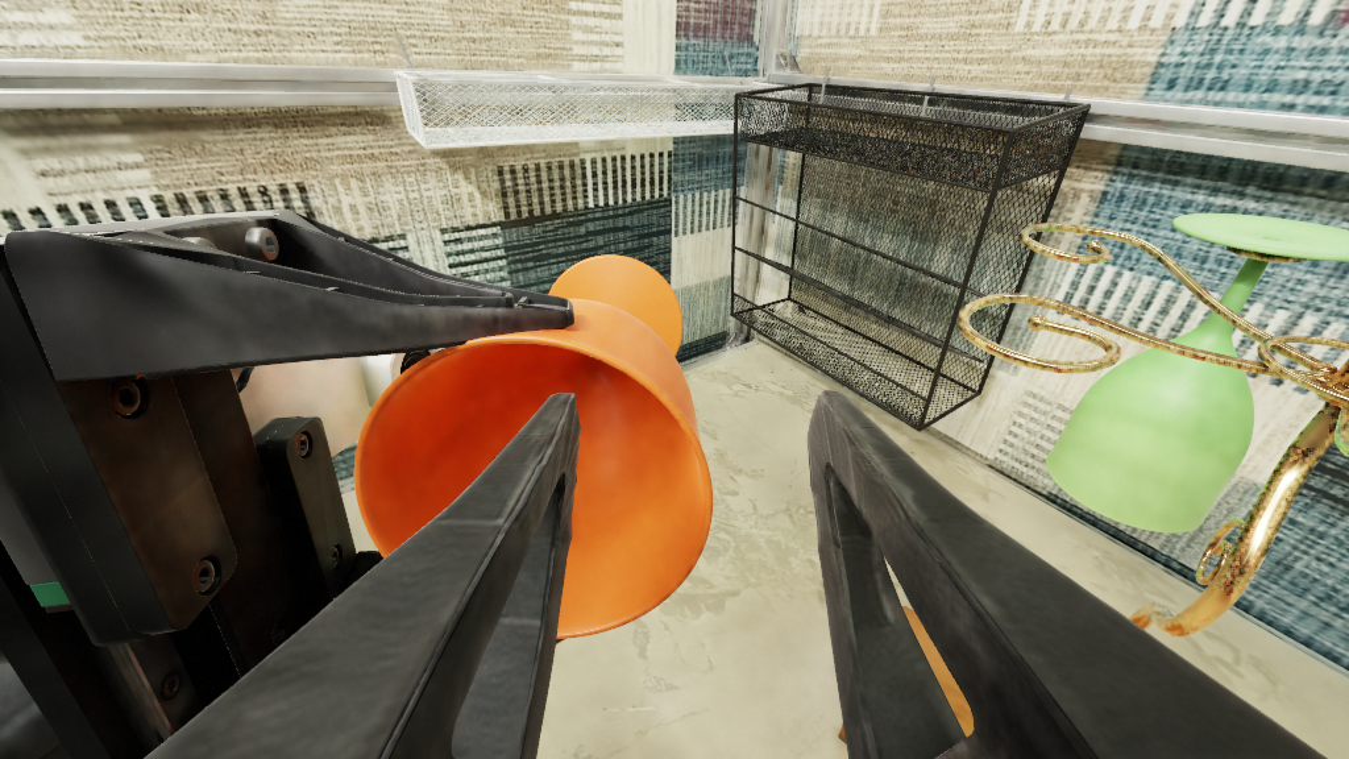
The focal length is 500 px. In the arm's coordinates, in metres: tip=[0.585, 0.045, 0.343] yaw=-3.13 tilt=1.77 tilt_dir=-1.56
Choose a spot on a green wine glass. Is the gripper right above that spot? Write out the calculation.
Green wine glass: pixel (1195, 442)
Where the gripper would land: below the image
Gap right in the image ≈ 0.279 m
Gap up in the image ≈ 0.130 m
Image right, in the arm's axes = (cos(yaw), sin(yaw)) = (cos(-3.13), sin(-3.13)) = (-1.000, -0.012)
Image up, in the arm's axes = (-sin(yaw), cos(yaw)) = (0.012, -1.000)
Move = gap right × image right + gap up × image up = 0.279 × (-1.000, -0.012) + 0.130 × (0.012, -1.000) = (-0.277, -0.133) m
New position = tip + move = (0.585, 0.045) + (-0.277, -0.133) = (0.308, -0.088) m
Length of the move = √((-0.277)² + (-0.133)²) = 0.307 m
Lined up (within 0.02 m)? 0.307 ≥ 0.02, so no
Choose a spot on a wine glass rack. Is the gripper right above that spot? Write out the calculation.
Wine glass rack: pixel (1311, 443)
Where the gripper would land: below the image
Gap right in the image ≈ 0.233 m
Gap up in the image ≈ 0.064 m
Image right, in the arm's axes = (cos(yaw), sin(yaw)) = (cos(-3.13), sin(-3.13)) = (-1.000, -0.012)
Image up, in the arm's axes = (-sin(yaw), cos(yaw)) = (0.012, -1.000)
Move = gap right × image right + gap up × image up = 0.233 × (-1.000, -0.012) + 0.064 × (0.012, -1.000) = (-0.232, -0.067) m
New position = tip + move = (0.585, 0.045) + (-0.232, -0.067) = (0.353, -0.022) m
Length of the move = √((-0.232)² + (-0.067)²) = 0.241 m
Lined up (within 0.02 m)? 0.241 ≥ 0.02, so no
